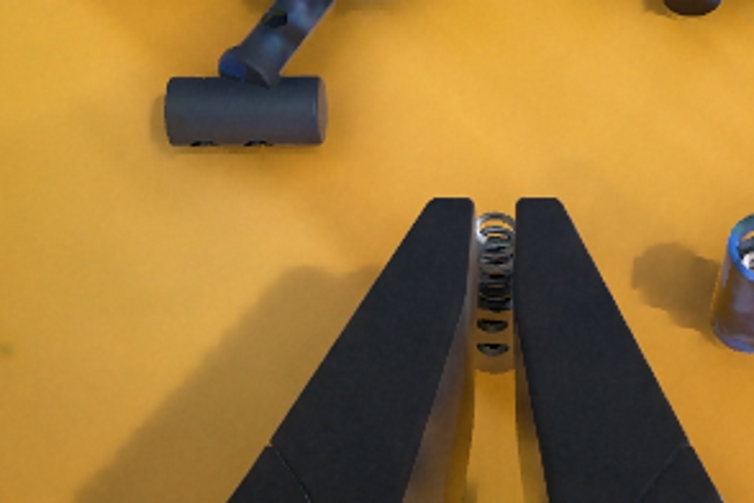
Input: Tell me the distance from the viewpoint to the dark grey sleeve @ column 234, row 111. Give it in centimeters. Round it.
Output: Approx. 17cm.
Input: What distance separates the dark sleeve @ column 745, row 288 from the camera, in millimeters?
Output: Approx. 154mm.
